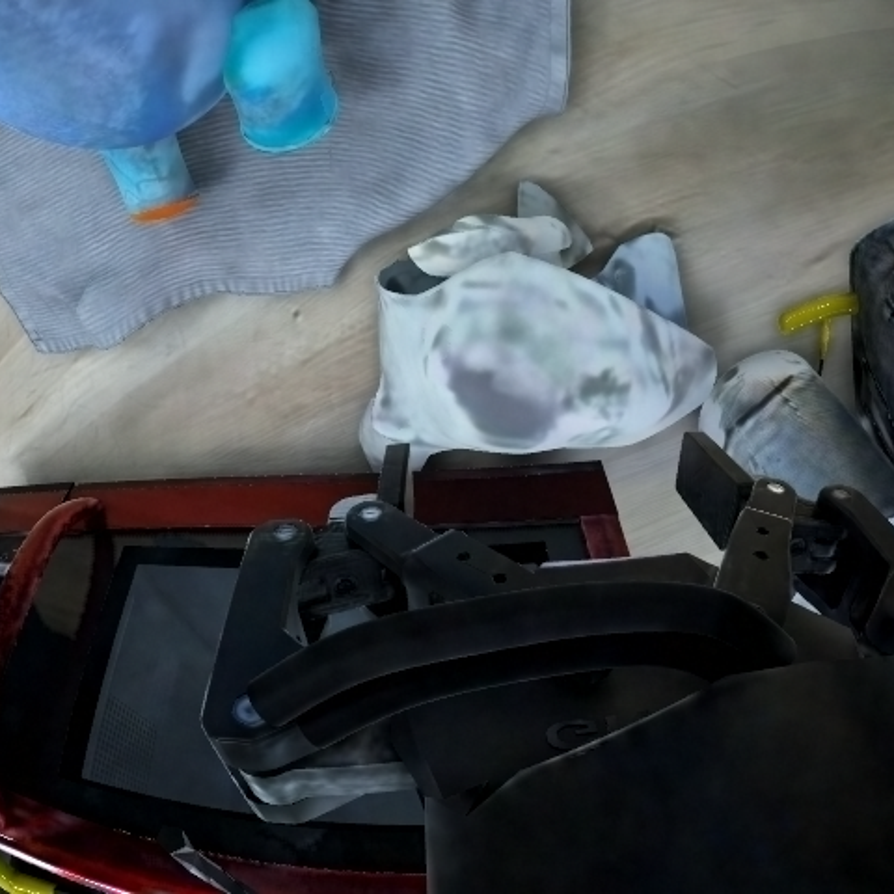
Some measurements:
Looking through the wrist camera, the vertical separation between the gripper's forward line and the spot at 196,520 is 9 centimeters down.
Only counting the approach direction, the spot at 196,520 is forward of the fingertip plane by 11 centimeters.
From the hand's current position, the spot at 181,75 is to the left.
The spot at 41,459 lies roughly 41 centimeters from the fingertips.
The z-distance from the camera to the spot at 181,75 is 12 centimeters.
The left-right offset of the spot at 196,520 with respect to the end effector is 19 centimeters to the left.
